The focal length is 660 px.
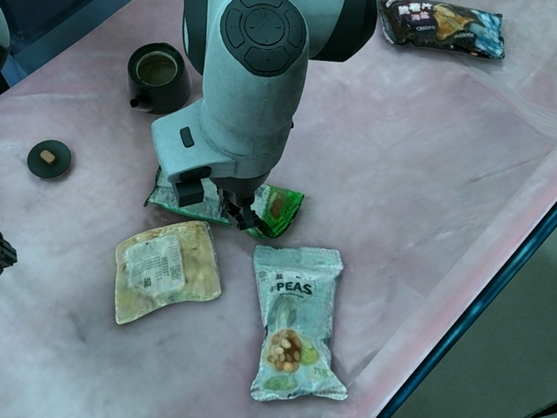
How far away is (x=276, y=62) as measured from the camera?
51.2 centimetres

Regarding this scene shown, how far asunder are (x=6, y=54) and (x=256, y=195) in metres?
0.43

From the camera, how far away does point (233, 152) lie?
0.61 meters

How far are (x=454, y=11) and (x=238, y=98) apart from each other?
632mm

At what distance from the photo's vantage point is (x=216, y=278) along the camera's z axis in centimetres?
87.3

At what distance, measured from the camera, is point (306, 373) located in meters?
0.82

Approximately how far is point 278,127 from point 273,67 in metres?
0.08

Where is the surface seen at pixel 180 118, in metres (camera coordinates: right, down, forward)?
(-0.095, -0.088, 0.637)

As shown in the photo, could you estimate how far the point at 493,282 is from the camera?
0.91 metres

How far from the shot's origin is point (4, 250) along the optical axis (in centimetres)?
71.0

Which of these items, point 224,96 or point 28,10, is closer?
point 224,96

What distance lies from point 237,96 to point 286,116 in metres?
0.06

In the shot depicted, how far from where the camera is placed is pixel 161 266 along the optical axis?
855mm

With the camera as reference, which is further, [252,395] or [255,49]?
[252,395]

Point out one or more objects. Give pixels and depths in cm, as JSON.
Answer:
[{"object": "black round container", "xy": [170, 75], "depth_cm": 100.2}]

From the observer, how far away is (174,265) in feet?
2.82

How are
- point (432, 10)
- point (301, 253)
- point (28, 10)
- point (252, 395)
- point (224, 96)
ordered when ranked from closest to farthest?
1. point (224, 96)
2. point (252, 395)
3. point (301, 253)
4. point (432, 10)
5. point (28, 10)

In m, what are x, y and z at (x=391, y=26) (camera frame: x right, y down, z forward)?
(0.181, -0.293, 1.057)
